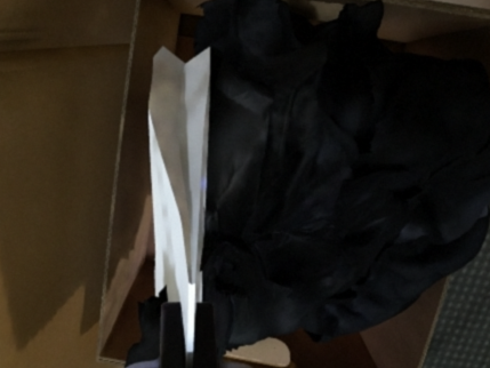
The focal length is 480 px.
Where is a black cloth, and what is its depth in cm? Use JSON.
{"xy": [402, 202], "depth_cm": 36.0}
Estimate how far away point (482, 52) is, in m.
0.43
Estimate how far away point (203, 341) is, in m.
0.14
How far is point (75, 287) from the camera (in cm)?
49.7
